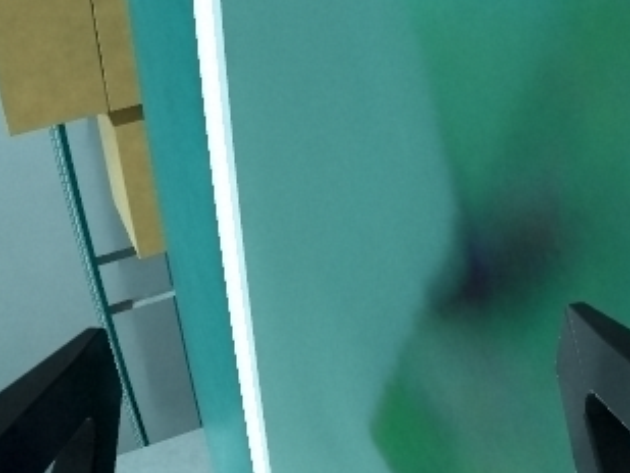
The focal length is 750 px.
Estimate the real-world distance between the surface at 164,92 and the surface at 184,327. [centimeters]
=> about 46.6 cm
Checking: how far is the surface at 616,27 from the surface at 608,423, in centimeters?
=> about 13.4 cm
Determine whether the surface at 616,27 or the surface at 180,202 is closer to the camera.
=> the surface at 616,27
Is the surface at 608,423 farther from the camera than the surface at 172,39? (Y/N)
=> N
